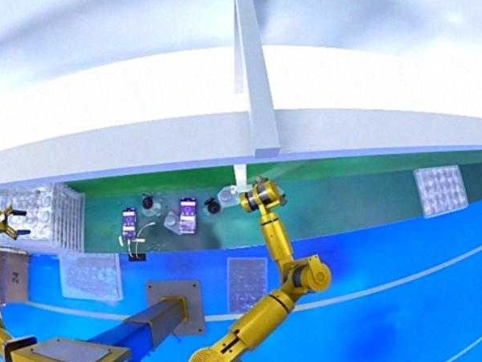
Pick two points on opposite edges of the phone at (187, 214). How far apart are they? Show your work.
Actual span: about 16.2 cm
Edge pixels: (187, 233), (188, 198)
Apparent span = sqrt((188 - 187)^2 + (233 - 198)^2) = 35 px
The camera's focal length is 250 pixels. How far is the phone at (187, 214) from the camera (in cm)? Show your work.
Distance = focal length * actual span / apparent span = 250 * 16.2 / 35 = 115.7 cm
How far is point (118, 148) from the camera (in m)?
0.307
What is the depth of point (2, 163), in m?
0.282
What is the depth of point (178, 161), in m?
0.308
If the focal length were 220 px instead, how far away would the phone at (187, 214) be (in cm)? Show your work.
Distance = focal length * actual span / apparent span = 220 * 16.2 / 35 = 101.8 cm
